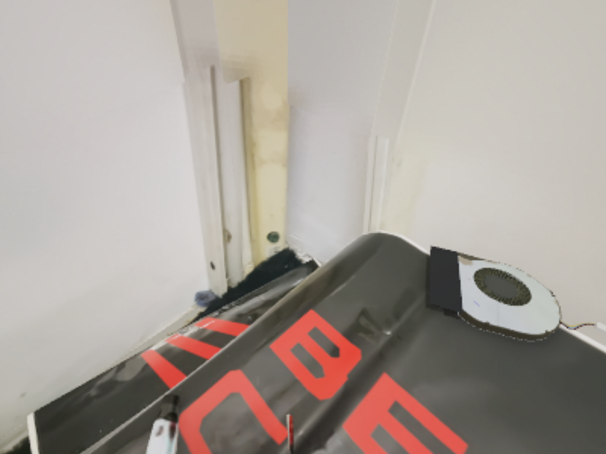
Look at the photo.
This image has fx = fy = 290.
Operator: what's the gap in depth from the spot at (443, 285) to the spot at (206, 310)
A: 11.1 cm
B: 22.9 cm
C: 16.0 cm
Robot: C
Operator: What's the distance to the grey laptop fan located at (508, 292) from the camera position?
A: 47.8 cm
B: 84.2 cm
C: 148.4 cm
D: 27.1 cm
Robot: D
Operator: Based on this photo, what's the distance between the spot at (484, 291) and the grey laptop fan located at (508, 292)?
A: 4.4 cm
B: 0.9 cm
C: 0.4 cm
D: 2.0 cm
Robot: D
